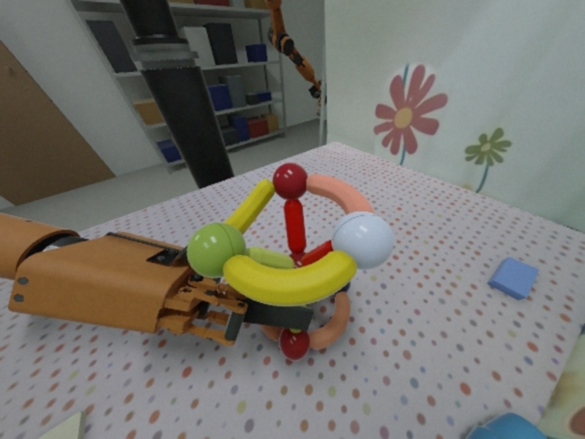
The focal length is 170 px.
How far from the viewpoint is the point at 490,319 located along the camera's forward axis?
211 millimetres

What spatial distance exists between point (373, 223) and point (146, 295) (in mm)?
152

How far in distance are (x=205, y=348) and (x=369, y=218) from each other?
240 mm

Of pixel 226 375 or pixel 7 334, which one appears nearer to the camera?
pixel 226 375

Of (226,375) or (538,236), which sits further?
(538,236)

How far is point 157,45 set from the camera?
0.408 m

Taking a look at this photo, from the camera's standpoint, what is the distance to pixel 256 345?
203 mm

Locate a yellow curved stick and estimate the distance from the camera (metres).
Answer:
(299,285), 0.084 metres

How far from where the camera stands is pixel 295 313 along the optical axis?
165 mm

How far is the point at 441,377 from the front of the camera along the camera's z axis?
0.176m

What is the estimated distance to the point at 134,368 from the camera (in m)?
0.193

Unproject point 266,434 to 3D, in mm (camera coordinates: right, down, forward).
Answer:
(-23, 195, 155)

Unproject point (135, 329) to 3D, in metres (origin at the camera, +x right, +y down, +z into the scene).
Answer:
(-0.108, 0.076, 0.118)

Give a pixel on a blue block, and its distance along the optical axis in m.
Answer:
[512, 277], 0.235 m

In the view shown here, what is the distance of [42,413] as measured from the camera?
0.172 metres

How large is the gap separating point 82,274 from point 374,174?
53.6 cm

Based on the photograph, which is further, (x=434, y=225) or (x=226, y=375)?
(x=434, y=225)

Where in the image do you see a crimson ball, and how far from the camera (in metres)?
(288, 348), 0.174 metres

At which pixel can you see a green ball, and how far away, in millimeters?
[210,255], 94 millimeters

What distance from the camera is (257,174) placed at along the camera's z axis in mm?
503

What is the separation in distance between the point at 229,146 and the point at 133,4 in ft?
7.087
